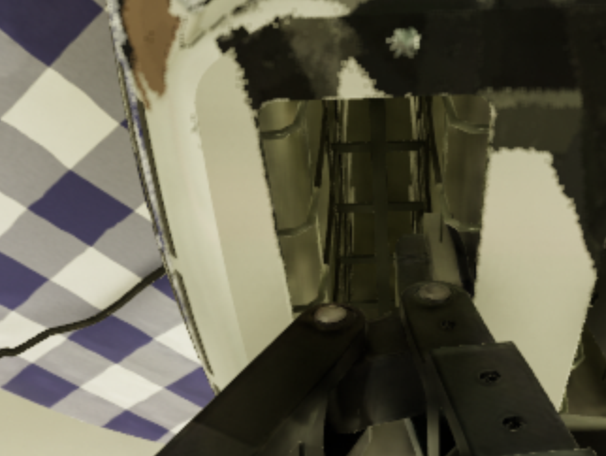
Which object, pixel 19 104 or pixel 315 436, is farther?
pixel 19 104

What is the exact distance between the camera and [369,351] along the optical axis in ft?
0.379

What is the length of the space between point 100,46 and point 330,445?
0.251m

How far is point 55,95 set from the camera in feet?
1.113

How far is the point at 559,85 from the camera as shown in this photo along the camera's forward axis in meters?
0.098

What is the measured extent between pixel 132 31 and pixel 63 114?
0.262 metres

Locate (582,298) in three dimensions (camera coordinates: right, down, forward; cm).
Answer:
(5.4, 1.4, 13.1)

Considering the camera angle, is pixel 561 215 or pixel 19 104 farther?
pixel 19 104

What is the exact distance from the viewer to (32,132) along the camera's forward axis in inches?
14.05

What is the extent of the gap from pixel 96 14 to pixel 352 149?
17.5 cm

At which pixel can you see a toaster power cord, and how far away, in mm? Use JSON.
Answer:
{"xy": [145, 283], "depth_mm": 423}

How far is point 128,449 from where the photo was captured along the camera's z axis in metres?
0.662

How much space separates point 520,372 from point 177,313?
0.377 m

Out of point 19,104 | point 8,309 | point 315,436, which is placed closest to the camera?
point 315,436

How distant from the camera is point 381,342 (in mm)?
118

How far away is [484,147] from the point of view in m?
0.126

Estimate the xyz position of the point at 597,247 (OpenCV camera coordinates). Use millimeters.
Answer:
(53, 4, 121)

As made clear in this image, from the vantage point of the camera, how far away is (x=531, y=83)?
0.098m
